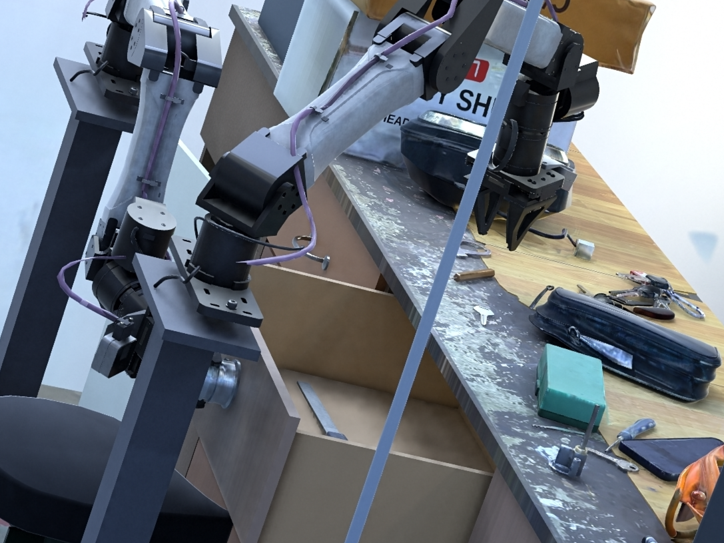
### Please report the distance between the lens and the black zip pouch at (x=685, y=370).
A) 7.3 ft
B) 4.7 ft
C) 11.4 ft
C)

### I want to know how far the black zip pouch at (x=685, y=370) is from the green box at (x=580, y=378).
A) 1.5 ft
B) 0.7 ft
B)

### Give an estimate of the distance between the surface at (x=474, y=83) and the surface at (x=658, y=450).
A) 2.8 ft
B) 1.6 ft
A)

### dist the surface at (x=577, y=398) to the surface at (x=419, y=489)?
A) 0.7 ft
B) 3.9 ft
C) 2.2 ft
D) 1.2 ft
A)

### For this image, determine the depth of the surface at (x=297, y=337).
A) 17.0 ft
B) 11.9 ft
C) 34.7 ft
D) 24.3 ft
B)

